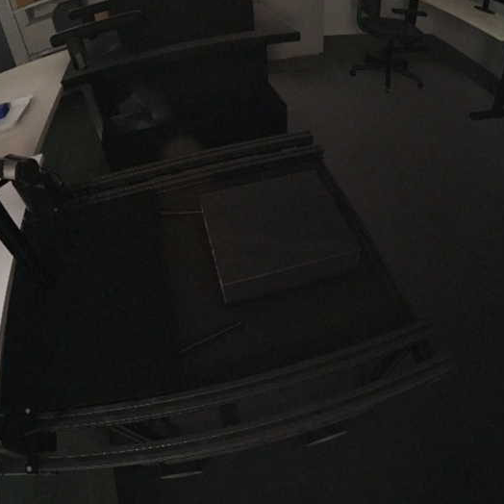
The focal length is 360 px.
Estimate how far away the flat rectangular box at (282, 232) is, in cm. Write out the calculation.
Physical size ≈ 25.9 cm
Edge pixels: (212, 250), (343, 217)
Apparent size = √((343 − 212)² + (250 − 217)²) = 135 px
Distance from the camera = focal length × physical size ÷ apparent size = 360 × 25.9 ÷ 135 = 69.1 cm
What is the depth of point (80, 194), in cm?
90.8
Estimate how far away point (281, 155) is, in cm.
89.7
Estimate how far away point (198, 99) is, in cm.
178.8
